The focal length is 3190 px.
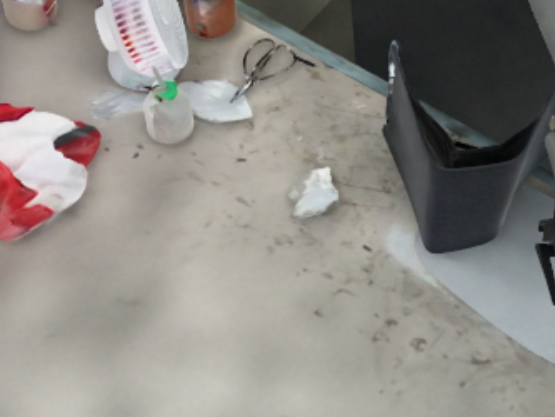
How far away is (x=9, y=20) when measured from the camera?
449.5 cm

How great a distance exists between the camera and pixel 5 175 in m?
4.260

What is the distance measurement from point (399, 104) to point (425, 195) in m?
0.136

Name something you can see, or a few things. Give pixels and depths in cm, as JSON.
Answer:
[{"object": "red white plastic bag", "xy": [20, 209], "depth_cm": 427.1}, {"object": "black bag", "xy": [439, 179], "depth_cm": 404.0}, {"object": "small white fan", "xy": [135, 7], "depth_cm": 423.5}]

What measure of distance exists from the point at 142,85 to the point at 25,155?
0.211 metres

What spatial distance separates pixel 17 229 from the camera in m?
4.260

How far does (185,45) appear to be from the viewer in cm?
436.1

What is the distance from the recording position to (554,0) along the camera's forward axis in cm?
383.2

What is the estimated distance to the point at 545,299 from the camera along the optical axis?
4.153 m

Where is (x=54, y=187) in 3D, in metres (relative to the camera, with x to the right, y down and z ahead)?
(-0.300, -0.028, 4.279)

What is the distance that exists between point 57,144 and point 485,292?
63.0 cm

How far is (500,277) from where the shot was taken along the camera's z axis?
4.179 m

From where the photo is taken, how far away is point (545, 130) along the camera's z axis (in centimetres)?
419.4

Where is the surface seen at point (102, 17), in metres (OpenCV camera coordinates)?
(-0.236, -0.258, 4.299)
